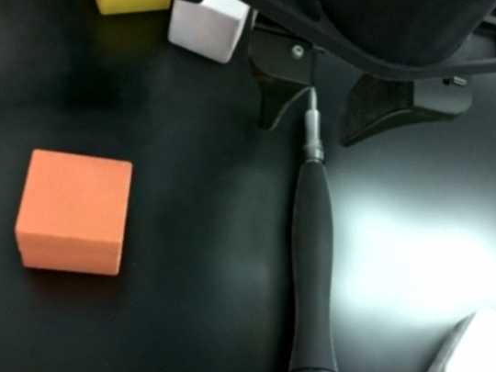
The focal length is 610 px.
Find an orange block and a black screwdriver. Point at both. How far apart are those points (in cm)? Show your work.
Orange block: at (60, 219), depth ≈ 20.7 cm
Black screwdriver: at (310, 357), depth ≈ 22.1 cm
Gap across the image ≈ 10.0 cm
Depth gap = 22.1 - 20.7 = 1.4 cm
Distance = √(gap across the image² + depth gap²) = √(10.0² + 1.4²) = 10.1 cm
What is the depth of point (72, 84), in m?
0.275
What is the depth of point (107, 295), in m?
0.231
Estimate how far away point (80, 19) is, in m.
0.296
